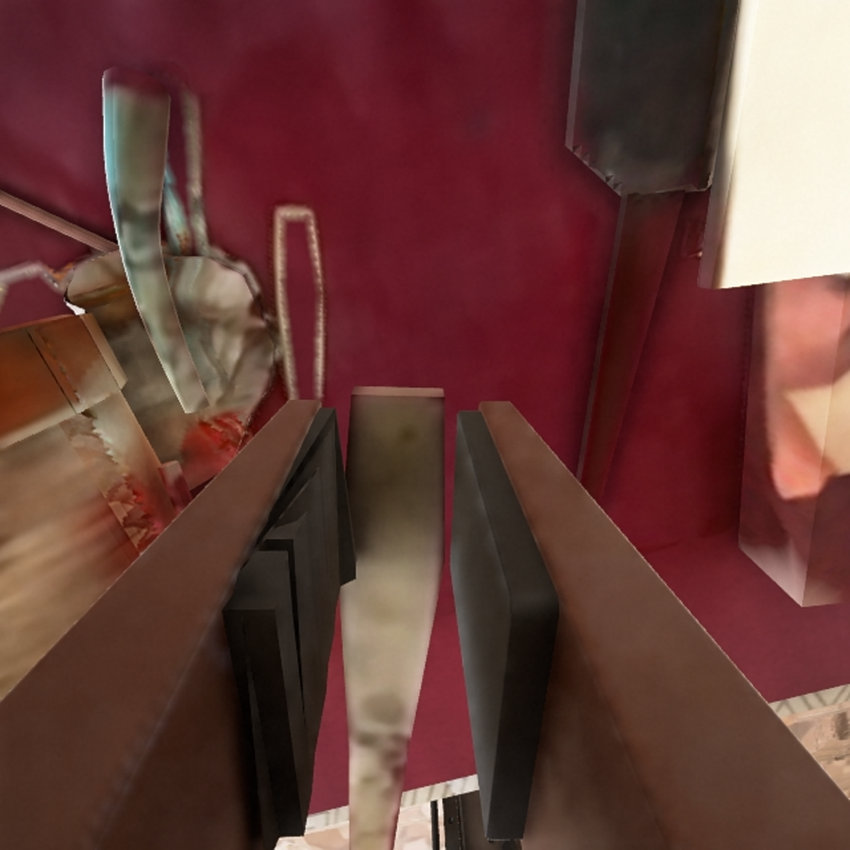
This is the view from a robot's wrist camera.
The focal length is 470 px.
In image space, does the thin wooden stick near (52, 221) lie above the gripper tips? Yes.
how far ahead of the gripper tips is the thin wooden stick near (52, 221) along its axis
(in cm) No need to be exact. Roughly 12 cm.
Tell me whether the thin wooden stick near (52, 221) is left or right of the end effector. The answer is left.
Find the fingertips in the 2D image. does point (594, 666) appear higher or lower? Point (594, 666) is lower in the 2D image.
